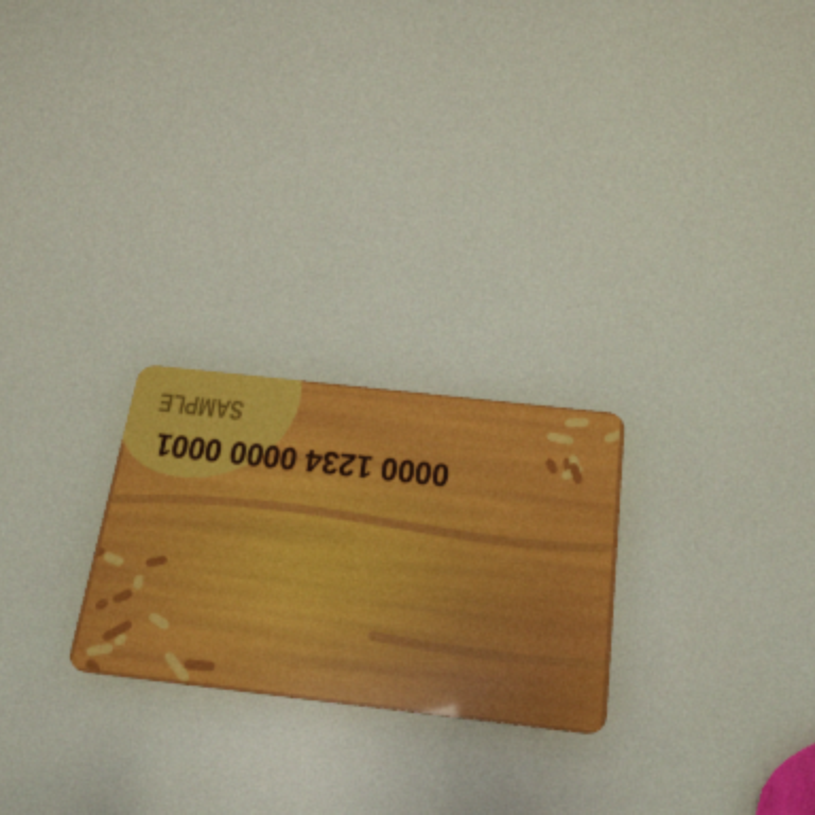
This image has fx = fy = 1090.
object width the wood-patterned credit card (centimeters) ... 5
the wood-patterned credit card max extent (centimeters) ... 9
